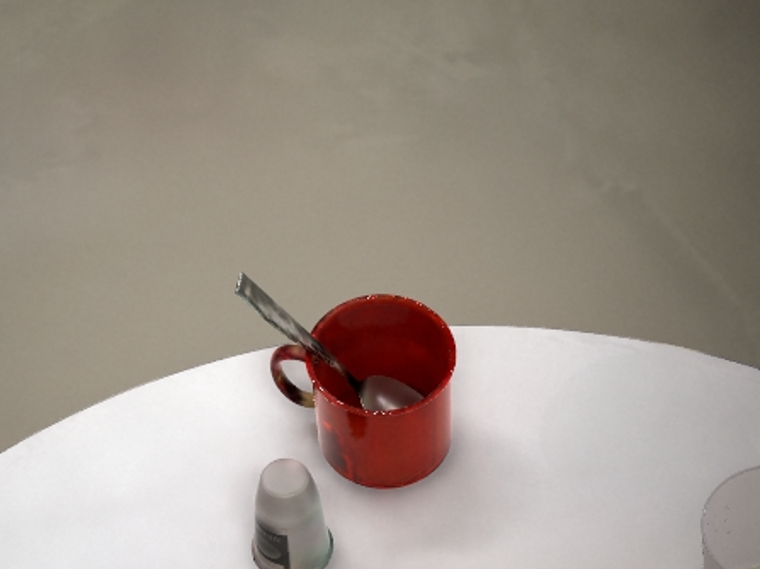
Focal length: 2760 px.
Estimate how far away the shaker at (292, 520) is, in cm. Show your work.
Real span ≈ 4.1 cm
Opposite edges: (255, 520), (326, 520)
Apparent span = 326 - 255 = 71 px
Depth = focal length × real span / apparent span = 2760 × 4.1 / 71 = 159.4 cm
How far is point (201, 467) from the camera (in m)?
1.628
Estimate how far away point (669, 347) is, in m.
1.656
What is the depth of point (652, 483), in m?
1.596
